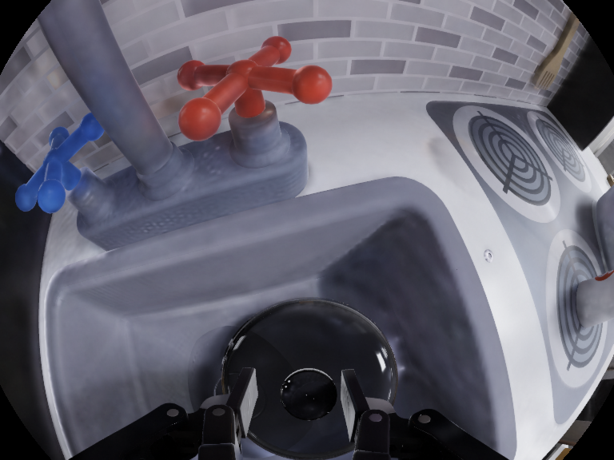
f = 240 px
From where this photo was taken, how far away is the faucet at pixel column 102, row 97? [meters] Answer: 0.043 m.
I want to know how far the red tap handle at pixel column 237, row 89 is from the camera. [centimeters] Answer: 6.0 cm.
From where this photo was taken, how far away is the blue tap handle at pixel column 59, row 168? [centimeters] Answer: 5.5 cm.
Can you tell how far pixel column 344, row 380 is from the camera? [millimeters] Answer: 101 mm.
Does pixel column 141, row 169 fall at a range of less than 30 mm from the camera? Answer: No.
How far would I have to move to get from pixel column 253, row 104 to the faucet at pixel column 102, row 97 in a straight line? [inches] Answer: 2.0 in.
